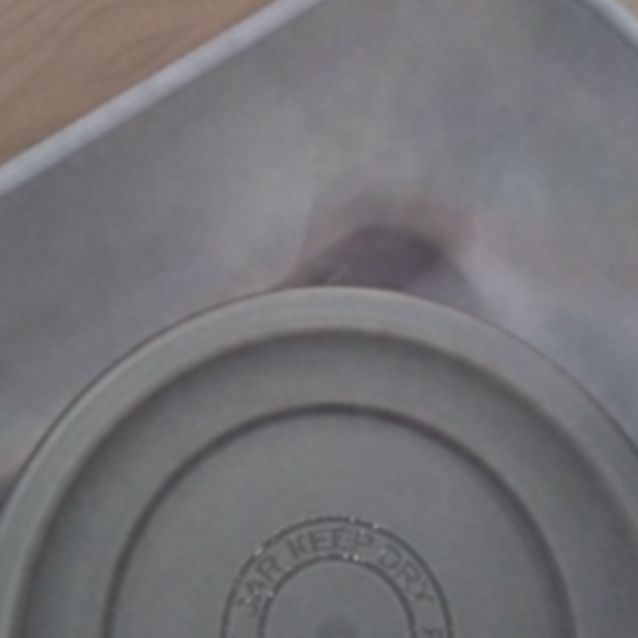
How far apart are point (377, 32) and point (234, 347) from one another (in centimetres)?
5.9

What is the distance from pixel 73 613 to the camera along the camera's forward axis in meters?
0.088

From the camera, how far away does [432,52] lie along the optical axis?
12.9 centimetres

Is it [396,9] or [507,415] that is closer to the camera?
[507,415]

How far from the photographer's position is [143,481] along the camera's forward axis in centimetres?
9.2

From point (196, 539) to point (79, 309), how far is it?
53mm

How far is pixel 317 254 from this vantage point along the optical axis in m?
0.183

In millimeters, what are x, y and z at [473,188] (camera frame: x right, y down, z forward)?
(31, -26, 159)

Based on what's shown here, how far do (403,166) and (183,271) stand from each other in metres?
0.051

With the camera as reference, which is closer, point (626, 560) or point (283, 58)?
point (626, 560)

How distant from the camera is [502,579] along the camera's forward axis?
9.4 centimetres

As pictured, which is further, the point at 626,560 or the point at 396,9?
the point at 396,9

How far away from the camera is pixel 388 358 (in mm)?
96

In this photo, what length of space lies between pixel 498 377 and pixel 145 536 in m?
0.045

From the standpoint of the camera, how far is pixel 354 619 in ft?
0.301

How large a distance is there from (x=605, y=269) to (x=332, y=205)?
0.055 m

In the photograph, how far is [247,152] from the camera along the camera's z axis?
0.413 ft

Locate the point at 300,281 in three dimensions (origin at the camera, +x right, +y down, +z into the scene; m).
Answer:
(-0.004, -0.009, 0.185)

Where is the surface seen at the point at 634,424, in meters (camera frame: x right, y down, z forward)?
(0.062, 0.020, 0.161)

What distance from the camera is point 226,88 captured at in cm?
10.8

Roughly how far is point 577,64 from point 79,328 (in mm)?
91
